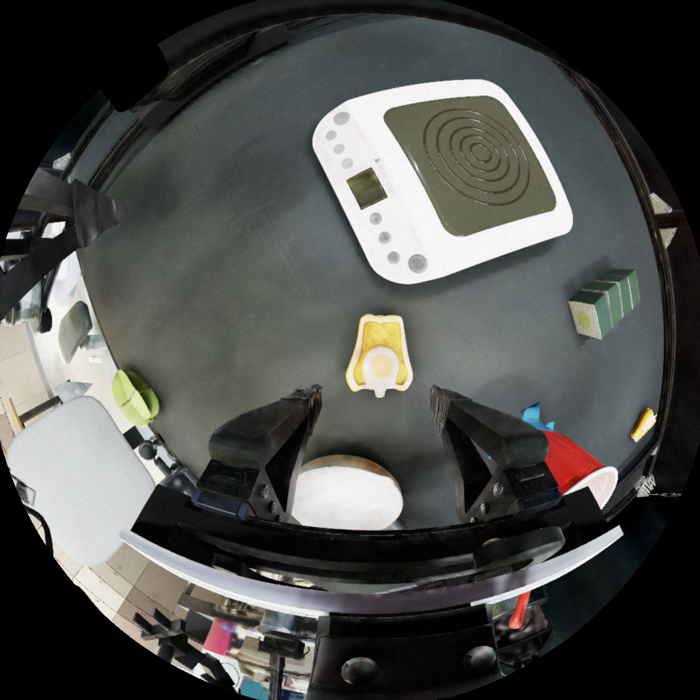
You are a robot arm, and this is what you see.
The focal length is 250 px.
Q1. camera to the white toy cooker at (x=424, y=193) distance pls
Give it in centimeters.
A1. 13.5 cm.

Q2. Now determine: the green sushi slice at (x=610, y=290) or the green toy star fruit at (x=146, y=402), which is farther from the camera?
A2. The green toy star fruit.

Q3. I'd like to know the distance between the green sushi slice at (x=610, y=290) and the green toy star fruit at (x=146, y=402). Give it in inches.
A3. 19.1 in.

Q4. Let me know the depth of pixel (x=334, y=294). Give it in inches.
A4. 7.5 in.

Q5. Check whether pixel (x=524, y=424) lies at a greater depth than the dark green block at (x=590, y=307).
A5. No.

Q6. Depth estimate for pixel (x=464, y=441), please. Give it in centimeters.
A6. 10.9 cm.

